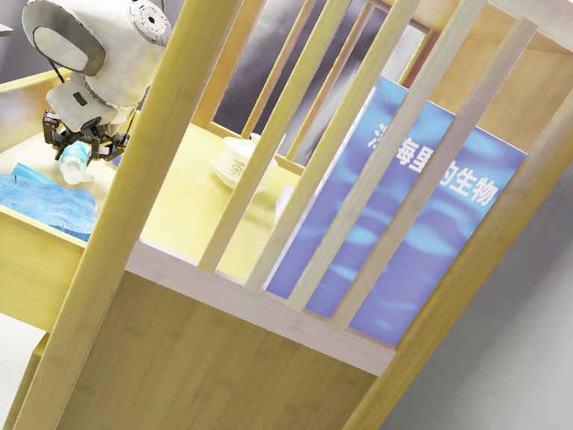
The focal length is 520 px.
Guess how far the point at (30, 381) is from the lens.
58.3 cm
Guess how far the point at (97, 103) is from the lens.
74.1 cm
Guess how far the point at (484, 187) is from the lens.
51.8 cm
Guess how far the point at (411, 136) is from the lens.
49.8 cm
Guess how far the point at (22, 393) is from the lens.
58.9 cm
Guess how far the point at (123, 55) is from the lens.
67.4 cm
